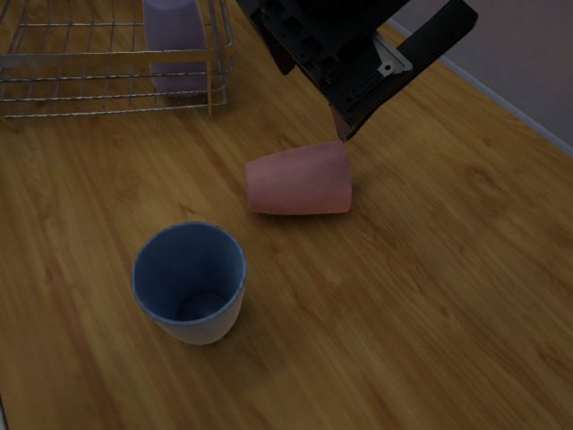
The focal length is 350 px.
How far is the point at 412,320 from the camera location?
353mm

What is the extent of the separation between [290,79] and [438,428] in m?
0.477

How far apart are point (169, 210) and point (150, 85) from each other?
222 mm

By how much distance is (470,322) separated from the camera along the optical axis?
1.171 feet

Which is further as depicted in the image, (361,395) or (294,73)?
(294,73)

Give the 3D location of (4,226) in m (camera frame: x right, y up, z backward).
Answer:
(-0.293, -0.012, -0.368)

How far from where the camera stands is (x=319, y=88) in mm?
228

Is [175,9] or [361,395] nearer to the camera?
[361,395]

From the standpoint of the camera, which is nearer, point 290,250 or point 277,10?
point 277,10

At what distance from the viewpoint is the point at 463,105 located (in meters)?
0.551

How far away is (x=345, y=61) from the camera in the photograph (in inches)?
8.96

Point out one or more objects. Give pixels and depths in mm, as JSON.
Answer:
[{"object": "silver wire dish rack", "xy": [56, 61], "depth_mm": 355}, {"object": "pink cup", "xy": [313, 186], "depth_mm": 355}, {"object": "blue cup", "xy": [185, 270], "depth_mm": 316}]

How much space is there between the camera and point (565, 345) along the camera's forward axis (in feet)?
1.159

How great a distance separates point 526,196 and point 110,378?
512mm

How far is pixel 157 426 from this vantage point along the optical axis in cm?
28.4

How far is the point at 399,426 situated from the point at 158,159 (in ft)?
1.246

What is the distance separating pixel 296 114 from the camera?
19.84 inches

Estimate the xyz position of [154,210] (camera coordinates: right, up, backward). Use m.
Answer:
(-0.147, 0.005, -0.395)
